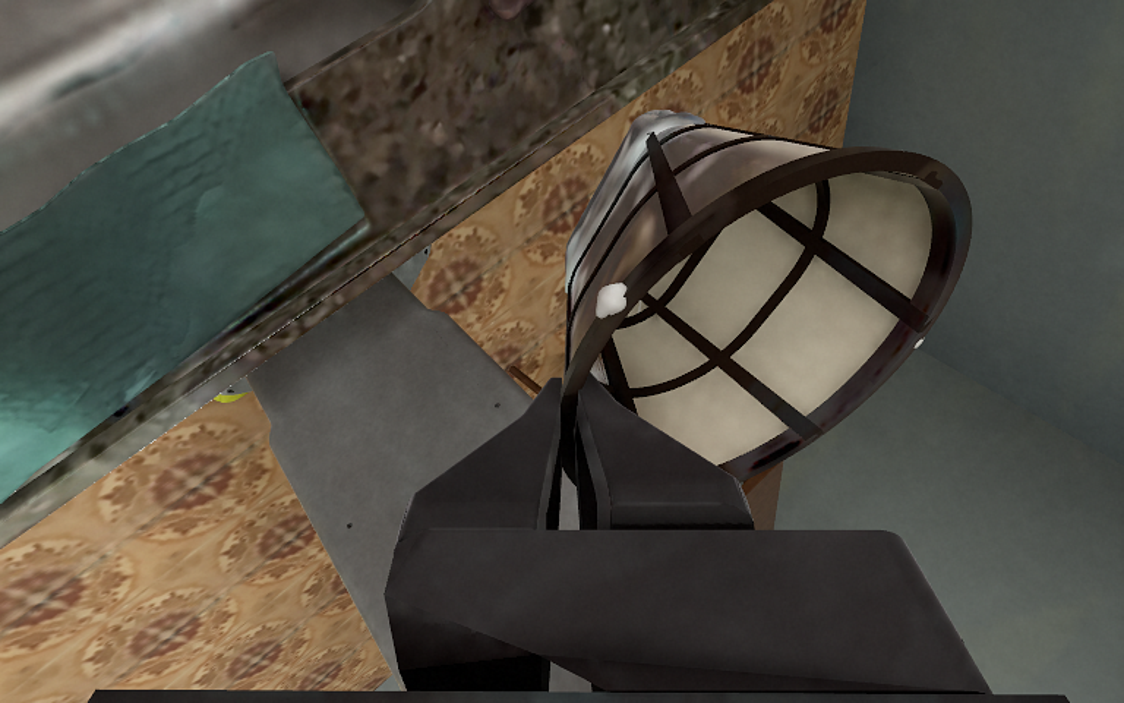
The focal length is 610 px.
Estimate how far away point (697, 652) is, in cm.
7.1
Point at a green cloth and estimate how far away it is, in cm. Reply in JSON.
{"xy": [259, 195], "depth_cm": 37.1}
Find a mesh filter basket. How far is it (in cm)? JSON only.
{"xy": [726, 300], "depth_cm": 21.2}
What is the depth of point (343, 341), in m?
0.545
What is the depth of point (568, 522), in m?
0.401
